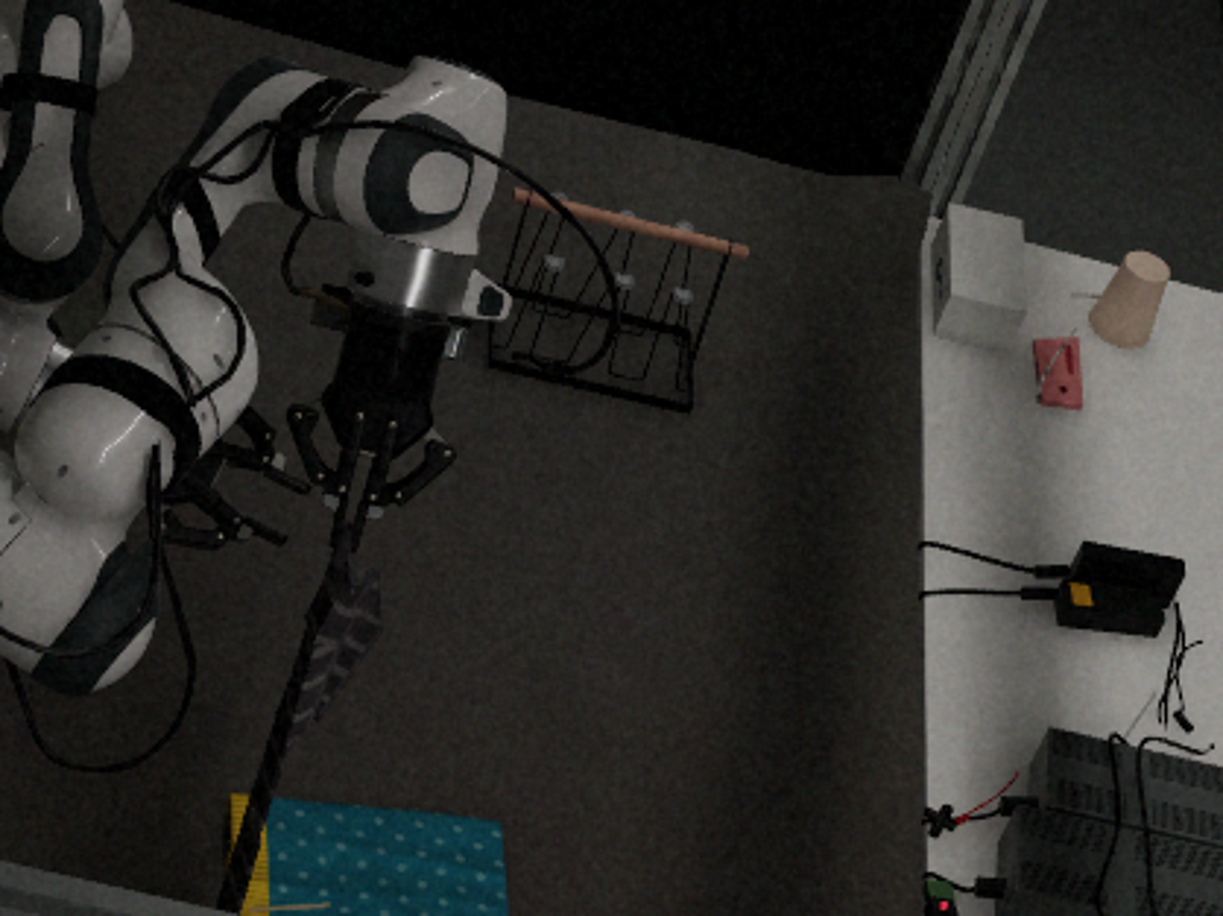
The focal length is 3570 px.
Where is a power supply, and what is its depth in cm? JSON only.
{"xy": [1198, 806], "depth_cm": 349.8}
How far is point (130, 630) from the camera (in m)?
2.286
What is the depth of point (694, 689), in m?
3.478
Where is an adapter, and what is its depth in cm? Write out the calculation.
Location: (1107, 569)
Edges: (1076, 553), (1178, 585)
Size in pixels = sqrt((1178 - 1076)^2 + (585 - 553)^2) = 107 px
Actual size ≈ 11.7 cm
Distance = focal length * actual size / size in pixels = 3570 * 11.7 / 107 = 390.4 cm
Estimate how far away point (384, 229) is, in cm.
253.3
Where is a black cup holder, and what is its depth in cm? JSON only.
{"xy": [718, 247], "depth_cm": 369.1}
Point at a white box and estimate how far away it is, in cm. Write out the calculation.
Location: (961, 308)
Edges: (931, 278), (1024, 278)
Size in pixels = 1024 - 931 = 93 px
Actual size ≈ 10.7 cm
Distance = focal length * actual size / size in pixels = 3570 * 10.7 / 93 = 410.7 cm
